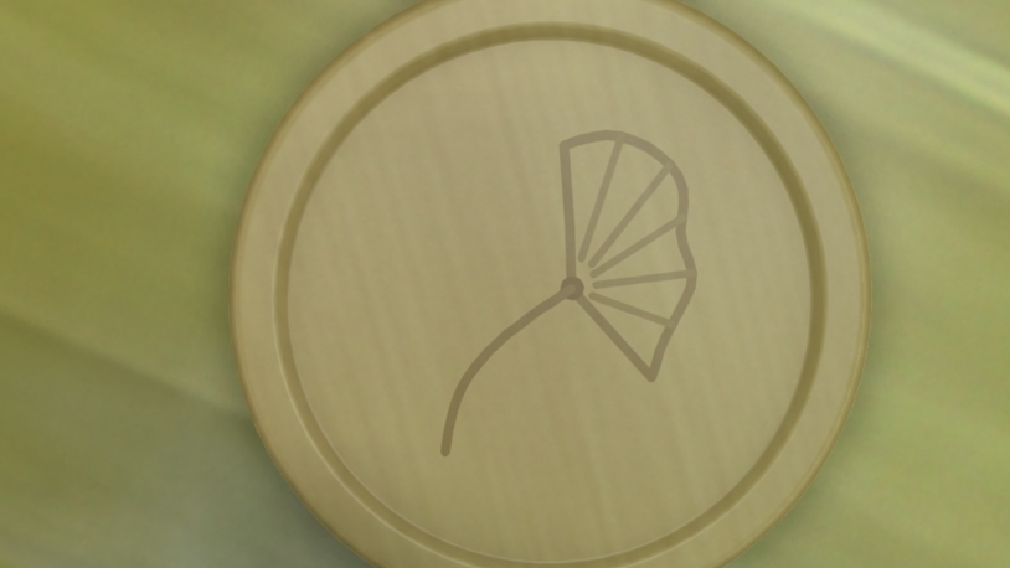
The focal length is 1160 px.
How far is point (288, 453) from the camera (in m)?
0.140
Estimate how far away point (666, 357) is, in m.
0.140
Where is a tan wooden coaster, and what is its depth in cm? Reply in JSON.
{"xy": [498, 352], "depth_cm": 14.0}
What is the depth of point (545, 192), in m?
0.137
